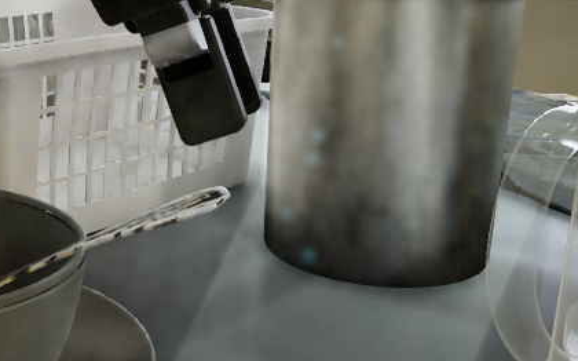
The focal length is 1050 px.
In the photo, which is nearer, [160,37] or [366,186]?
[160,37]

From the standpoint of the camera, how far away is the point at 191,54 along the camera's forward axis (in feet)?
1.051

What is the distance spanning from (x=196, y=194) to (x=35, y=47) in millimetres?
187

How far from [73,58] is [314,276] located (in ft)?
0.562

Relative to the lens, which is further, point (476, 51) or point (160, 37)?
point (476, 51)

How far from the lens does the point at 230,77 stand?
332 mm

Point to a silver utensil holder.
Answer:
(337,203)

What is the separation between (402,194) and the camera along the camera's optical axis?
21.01 inches

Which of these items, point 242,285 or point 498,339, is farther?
point 242,285

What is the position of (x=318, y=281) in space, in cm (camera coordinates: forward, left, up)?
(55.4, -1.5, -5.3)

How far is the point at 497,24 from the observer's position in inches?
20.68

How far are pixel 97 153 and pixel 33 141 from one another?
0.219 metres

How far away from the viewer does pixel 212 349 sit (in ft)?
1.531

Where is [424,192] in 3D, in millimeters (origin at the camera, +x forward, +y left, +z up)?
(535, -68, -6)

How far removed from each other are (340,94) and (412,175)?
54mm

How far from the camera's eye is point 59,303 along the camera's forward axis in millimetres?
349

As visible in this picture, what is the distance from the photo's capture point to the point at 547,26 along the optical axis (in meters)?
1.401

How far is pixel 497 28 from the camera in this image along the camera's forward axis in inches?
20.71
